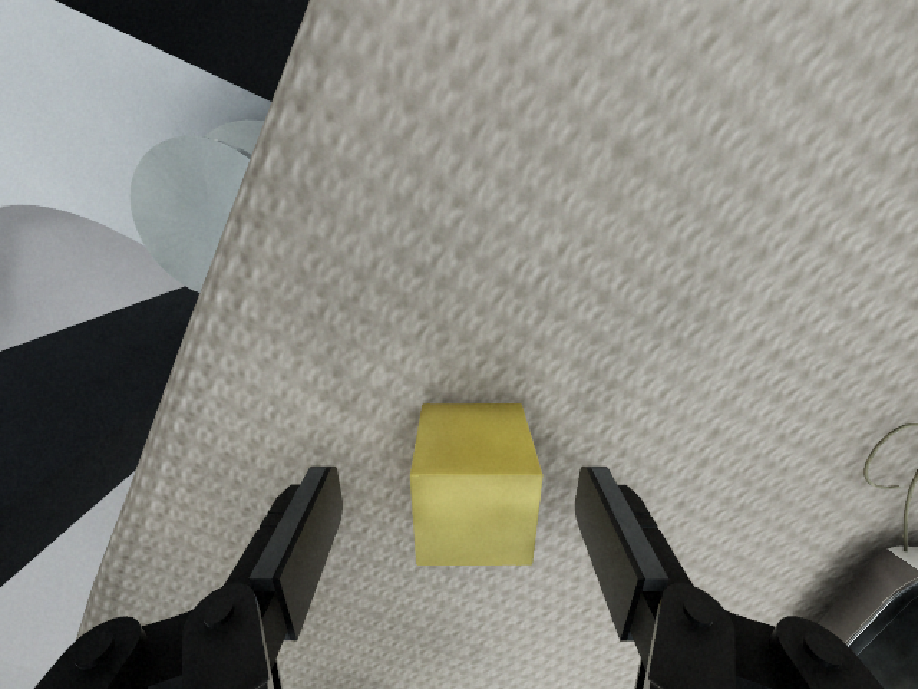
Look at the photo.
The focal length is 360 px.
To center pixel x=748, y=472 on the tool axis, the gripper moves 114 mm right and 16 mm down.
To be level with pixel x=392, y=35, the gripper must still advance 20 mm.
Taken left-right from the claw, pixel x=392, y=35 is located 16 mm left.
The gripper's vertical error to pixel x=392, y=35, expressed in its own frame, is 122 mm up.
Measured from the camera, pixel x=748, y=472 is 143 mm away.
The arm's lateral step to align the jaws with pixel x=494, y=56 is 9 mm right.
